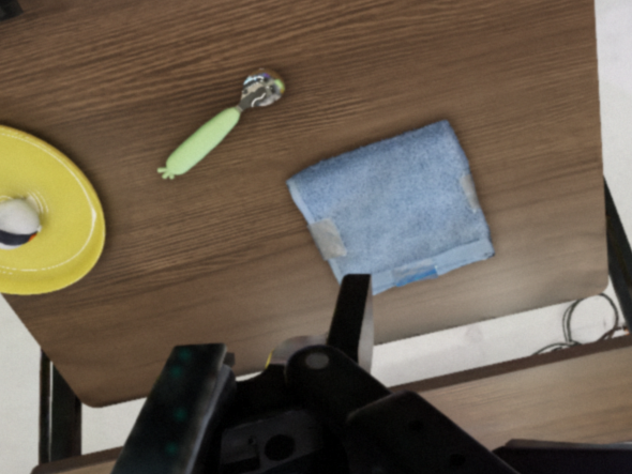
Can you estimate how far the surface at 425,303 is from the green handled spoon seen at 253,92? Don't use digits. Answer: Two hundred ninety-seven millimetres.
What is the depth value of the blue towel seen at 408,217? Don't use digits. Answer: Six hundred eight millimetres.
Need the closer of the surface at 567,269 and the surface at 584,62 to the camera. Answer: The surface at 584,62.
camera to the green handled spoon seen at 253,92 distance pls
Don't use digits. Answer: Five hundred forty-seven millimetres.
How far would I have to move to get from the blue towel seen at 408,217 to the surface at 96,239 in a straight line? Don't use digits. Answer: Three hundred seven millimetres.
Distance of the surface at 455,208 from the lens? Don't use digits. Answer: Six hundred millimetres.
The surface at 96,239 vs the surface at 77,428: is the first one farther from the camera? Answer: Nope.
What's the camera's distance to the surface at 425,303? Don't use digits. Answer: Six hundred seventy-six millimetres.
